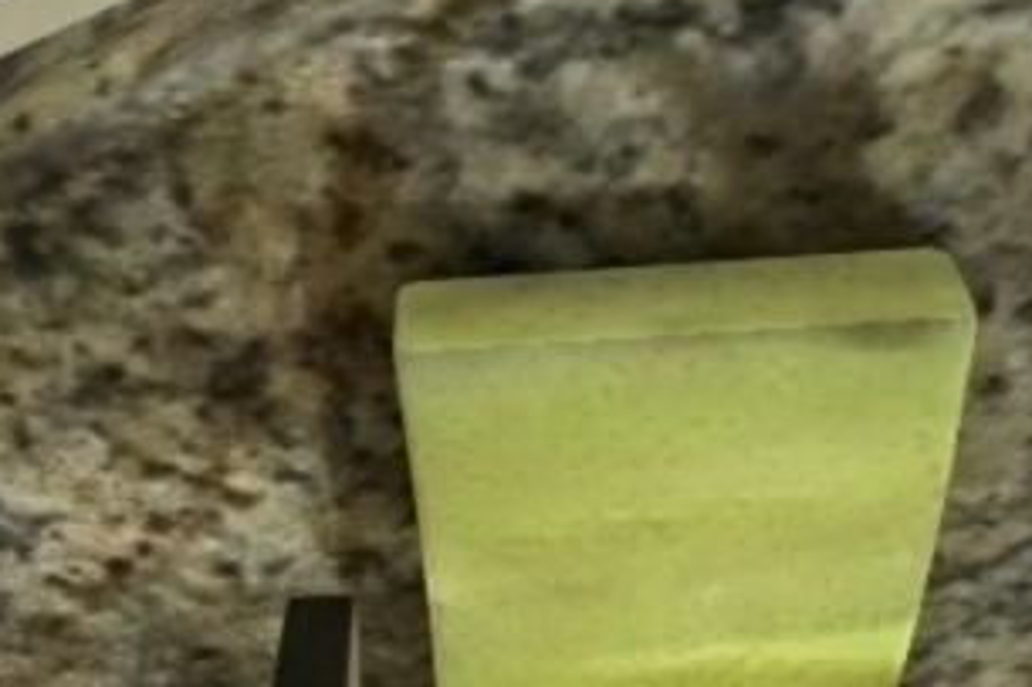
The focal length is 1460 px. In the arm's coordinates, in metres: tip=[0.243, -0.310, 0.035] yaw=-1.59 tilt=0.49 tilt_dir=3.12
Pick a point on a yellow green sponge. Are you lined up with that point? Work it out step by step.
Yellow green sponge: at (712, 533)
Going straight down, the gripper lands at: (714, 508)
Error right in the picture ~ 0.000 m
Error up in the picture ~ -0.005 m
Picture right, in the arm's axes = (cos(yaw), sin(yaw)) = (cos(-1.59), sin(-1.59)) = (-0.019, -1.000)
Picture up, in the arm's axes = (-sin(yaw), cos(yaw)) = (1.000, -0.019)
Move = error right * picture right + error up * picture up = 0.000 * (-0.019, -1.000) + (-0.005) * (1.000, -0.019) = (-0.005, 0.000) m
Target = tip + move = (0.243, -0.310) + (-0.005, 0.000) = (0.238, -0.310) m
Distance to move = sqrt((-0.005)**2 + 0.000**2) = 0.005 m
Lined up (within 0.02 m)? 0.005 < 0.02, so yes
